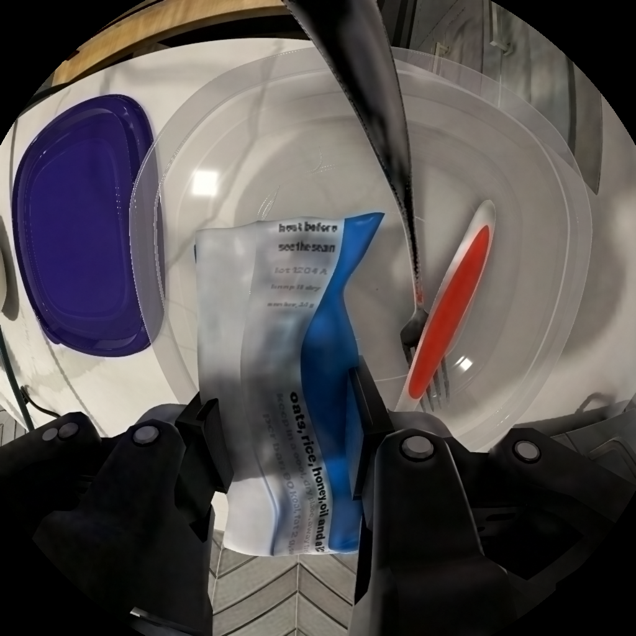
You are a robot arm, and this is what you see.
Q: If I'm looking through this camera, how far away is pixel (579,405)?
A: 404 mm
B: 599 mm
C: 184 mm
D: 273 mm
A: C
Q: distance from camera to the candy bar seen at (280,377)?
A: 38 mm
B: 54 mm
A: B
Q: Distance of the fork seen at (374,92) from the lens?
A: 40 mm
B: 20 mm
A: A
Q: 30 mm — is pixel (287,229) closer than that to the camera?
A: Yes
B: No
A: B
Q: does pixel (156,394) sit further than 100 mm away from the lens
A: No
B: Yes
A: B
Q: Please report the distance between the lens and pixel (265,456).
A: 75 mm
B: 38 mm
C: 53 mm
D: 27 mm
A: C
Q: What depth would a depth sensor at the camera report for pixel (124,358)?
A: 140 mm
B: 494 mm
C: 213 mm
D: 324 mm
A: A
